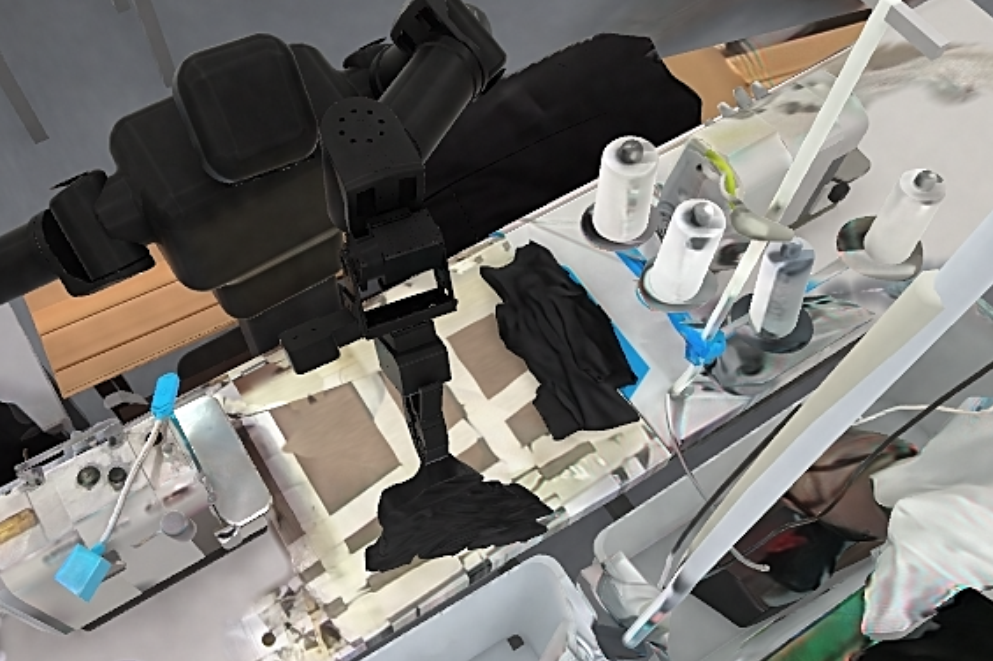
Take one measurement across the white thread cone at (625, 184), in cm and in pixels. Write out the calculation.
Real size ~ 16.1 cm
Endpoints: (616, 240), (634, 137)
Size in the image = sqrt((634 - 616)**2 + (240 - 137)**2) = 105 px
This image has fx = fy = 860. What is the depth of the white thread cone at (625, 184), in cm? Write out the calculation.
Depth = focal length * real size / size in the image = 860 * 16.1 / 105 = 131.9 cm
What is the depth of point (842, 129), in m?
1.402
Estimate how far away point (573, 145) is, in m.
1.882
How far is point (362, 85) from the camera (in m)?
1.220
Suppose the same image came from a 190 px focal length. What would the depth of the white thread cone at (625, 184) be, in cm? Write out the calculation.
Depth = focal length * real size / size in the image = 190 * 16.1 / 105 = 29.1 cm
